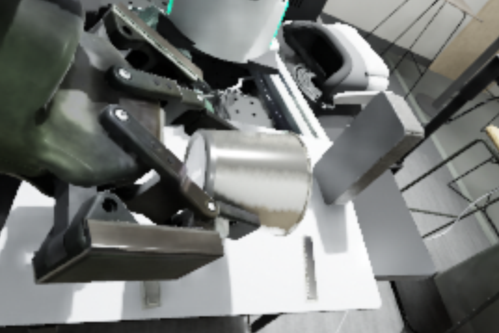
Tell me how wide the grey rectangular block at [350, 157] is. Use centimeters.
approx. 5.8 cm
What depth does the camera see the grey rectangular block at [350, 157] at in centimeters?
approx. 32.6 cm
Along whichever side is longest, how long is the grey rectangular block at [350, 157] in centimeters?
approx. 12.8 cm
